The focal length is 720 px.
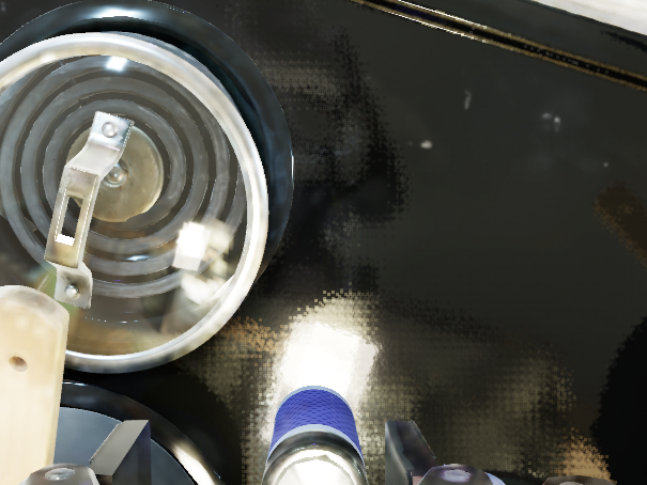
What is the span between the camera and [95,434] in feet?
1.11

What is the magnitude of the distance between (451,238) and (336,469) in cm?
15.5

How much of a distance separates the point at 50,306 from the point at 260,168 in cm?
17.5

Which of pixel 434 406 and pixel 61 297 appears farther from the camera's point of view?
pixel 434 406

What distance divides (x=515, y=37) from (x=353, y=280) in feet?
0.50

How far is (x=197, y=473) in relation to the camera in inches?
15.36

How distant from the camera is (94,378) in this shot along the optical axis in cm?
39.1

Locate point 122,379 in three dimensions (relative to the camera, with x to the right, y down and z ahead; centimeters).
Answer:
(-11.2, 7.6, 39.1)

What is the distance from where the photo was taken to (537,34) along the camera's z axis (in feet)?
1.25

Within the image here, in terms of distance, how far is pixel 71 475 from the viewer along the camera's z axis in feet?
0.40

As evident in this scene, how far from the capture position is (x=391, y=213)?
390 millimetres

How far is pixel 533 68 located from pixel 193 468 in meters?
0.28

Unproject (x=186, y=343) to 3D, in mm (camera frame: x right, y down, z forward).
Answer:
(-73, 54, 377)

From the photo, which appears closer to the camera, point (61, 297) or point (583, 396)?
point (61, 297)

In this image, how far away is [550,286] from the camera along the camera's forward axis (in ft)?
1.29

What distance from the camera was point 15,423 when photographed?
8.95 inches
